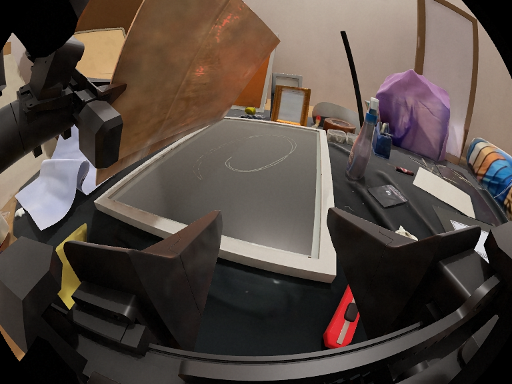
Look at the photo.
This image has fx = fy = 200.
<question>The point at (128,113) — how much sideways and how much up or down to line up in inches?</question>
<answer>Left: 8.4 inches, then up: 2.9 inches.</answer>
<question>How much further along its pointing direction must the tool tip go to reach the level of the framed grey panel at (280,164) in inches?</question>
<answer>Approximately 14.0 inches.</answer>
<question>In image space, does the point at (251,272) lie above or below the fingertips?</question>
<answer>Below.</answer>
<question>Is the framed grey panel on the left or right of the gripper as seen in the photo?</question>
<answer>Right.</answer>
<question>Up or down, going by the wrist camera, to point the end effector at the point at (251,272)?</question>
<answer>Down.</answer>
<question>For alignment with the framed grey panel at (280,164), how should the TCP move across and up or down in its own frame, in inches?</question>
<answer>Right: 1.7 inches, then down: 2.3 inches.</answer>
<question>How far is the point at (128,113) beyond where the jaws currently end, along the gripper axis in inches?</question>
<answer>Approximately 7.2 inches.</answer>
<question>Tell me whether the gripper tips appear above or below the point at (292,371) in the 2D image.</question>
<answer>Above.</answer>
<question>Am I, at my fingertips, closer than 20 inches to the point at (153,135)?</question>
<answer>Yes.</answer>
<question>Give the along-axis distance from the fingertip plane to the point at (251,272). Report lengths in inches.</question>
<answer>Approximately 3.6 inches.</answer>
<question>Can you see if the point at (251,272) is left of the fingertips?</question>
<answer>Yes.</answer>
